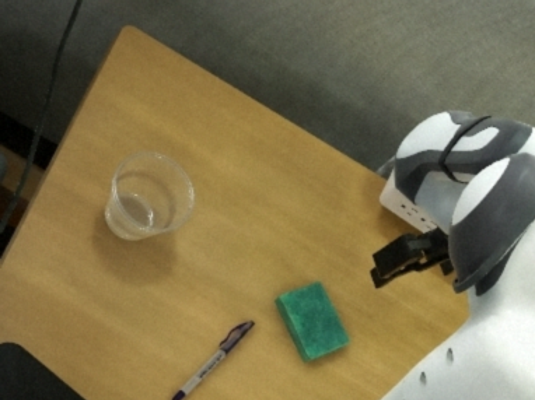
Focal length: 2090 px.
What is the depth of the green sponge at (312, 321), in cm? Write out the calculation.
Real size ~ 8.2 cm
Edge pixels: (297, 289), (327, 353)
Size in pixels = sqrt((327 - 297)**2 + (353 - 289)**2) = 71 px
Distance from the camera = focal length * real size / size in pixels = 2090 * 8.2 / 71 = 241.4 cm
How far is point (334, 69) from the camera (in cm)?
257.3
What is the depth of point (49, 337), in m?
2.266
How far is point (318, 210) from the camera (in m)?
2.501
